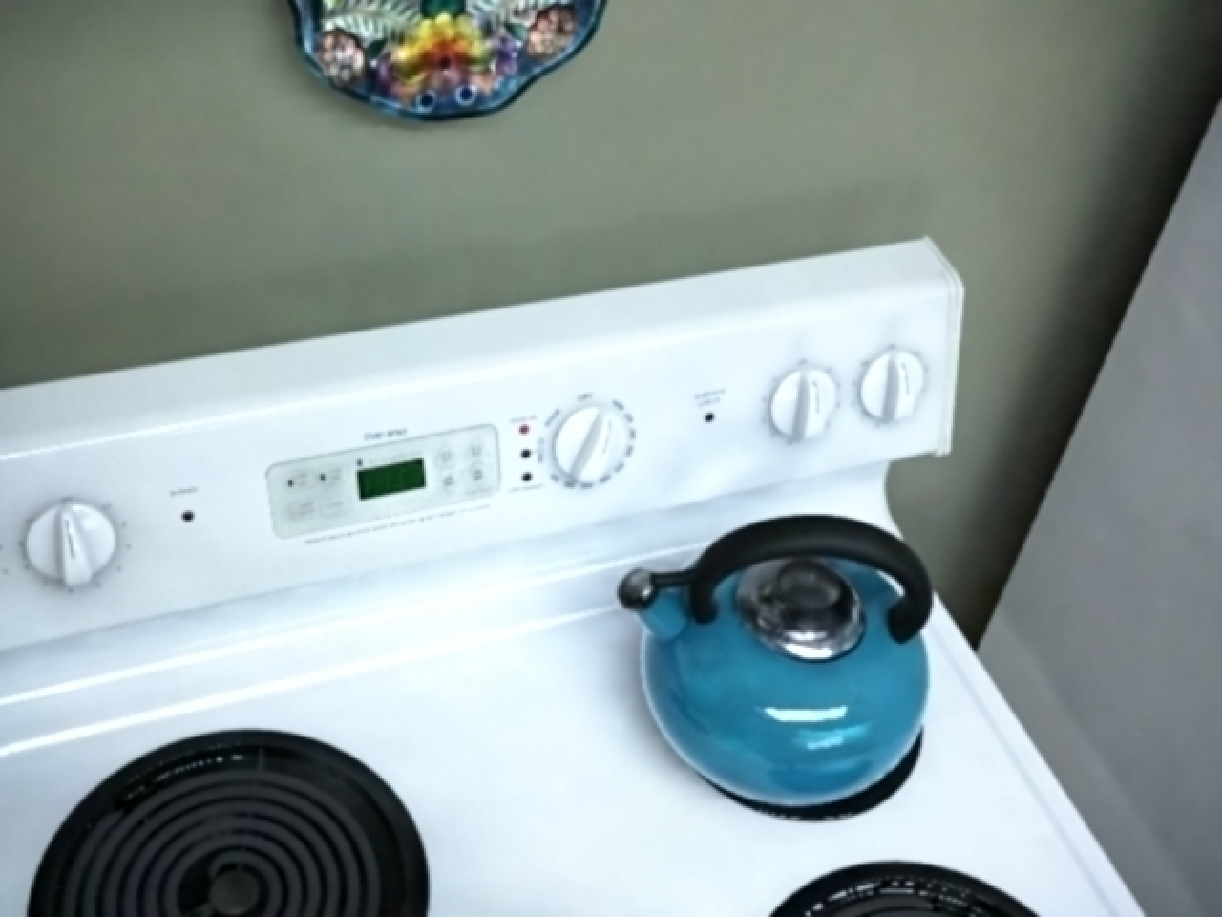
the stove knob at <60, 547> width estimate: 0.051 m
estimated depth of the blue kettle at <728, 707>: 1.006 m
the stove knob at <60, 547> depth (from camera): 0.916 m
Distance (the kettle lid at <768, 600>, the stove knob at <60, 547>): 0.444 m
